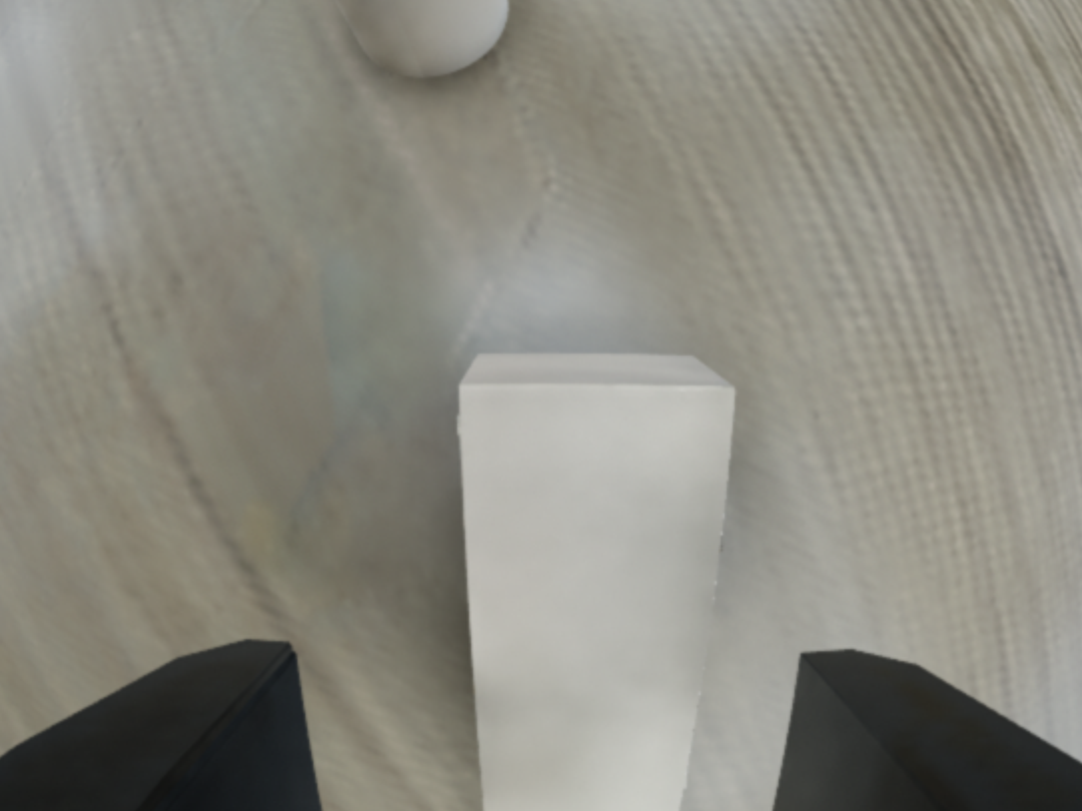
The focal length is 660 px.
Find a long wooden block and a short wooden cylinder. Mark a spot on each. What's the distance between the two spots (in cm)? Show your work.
Long wooden block: at (591, 610), depth ≈ 7.5 cm
Short wooden cylinder: at (422, 22), depth ≈ 8.2 cm
Offset in the image plane ≈ 9.0 cm
Depth offset = 8.2 - 7.5 = 0.7 cm
Distance = √(offset in the image plane² + depth offset²) = √(9.0² + 0.7²) = 9.0 cm
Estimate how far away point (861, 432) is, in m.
0.12
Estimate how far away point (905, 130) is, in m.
0.10
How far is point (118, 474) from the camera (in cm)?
11.7
